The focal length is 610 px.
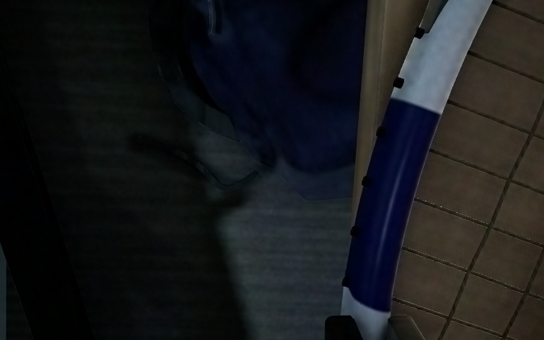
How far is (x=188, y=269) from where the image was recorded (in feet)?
3.14

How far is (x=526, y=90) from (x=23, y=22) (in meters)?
0.85

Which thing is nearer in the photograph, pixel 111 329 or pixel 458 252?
pixel 458 252

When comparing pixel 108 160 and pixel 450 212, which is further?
pixel 108 160

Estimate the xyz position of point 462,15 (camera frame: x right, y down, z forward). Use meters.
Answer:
(0.044, -0.036, 0.144)

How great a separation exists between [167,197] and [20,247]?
8.72 inches

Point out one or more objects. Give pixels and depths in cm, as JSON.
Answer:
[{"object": "tennis racket", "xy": [381, 242], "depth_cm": 15.3}]

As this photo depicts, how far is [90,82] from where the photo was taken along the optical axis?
0.90m

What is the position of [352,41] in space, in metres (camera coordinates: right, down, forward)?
(0.101, -0.162, 0.777)

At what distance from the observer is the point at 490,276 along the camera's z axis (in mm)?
186

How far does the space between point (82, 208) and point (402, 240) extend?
2.775 feet

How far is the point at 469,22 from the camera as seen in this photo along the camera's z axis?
144 mm

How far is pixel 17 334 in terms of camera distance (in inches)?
37.99

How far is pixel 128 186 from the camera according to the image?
3.056ft

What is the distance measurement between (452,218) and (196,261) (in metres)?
0.80

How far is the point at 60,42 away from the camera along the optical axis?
2.932 feet

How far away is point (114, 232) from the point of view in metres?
0.94

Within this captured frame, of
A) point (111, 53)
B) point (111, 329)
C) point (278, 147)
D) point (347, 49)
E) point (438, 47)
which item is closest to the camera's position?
point (438, 47)
